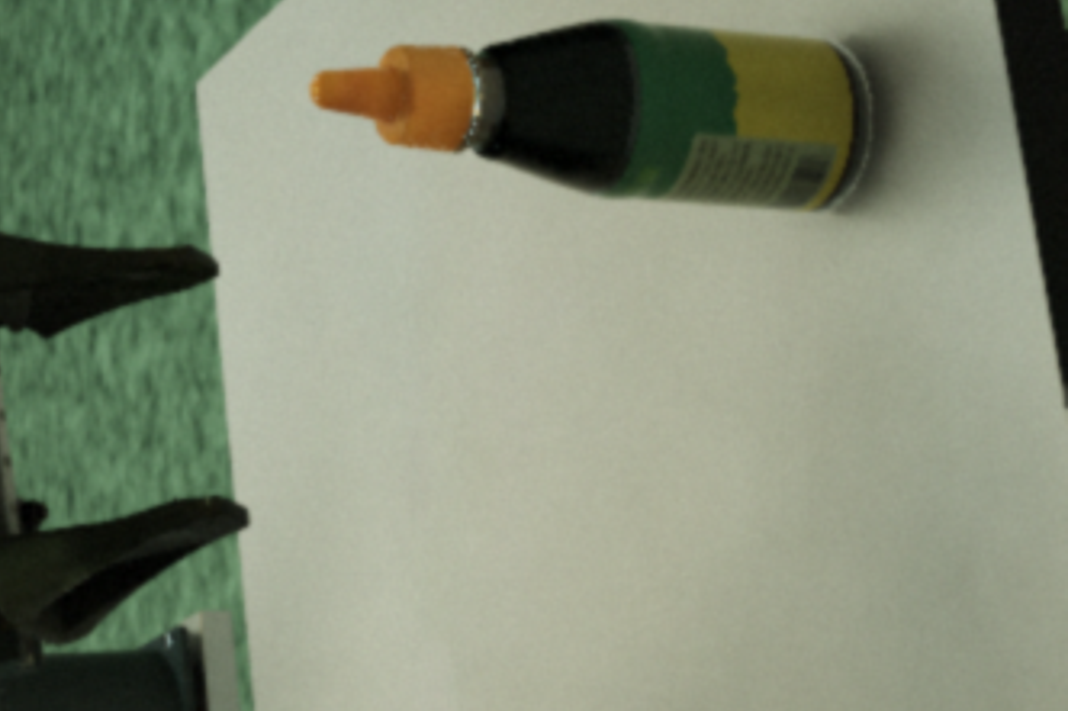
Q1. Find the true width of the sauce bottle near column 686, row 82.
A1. About 5.4 cm.

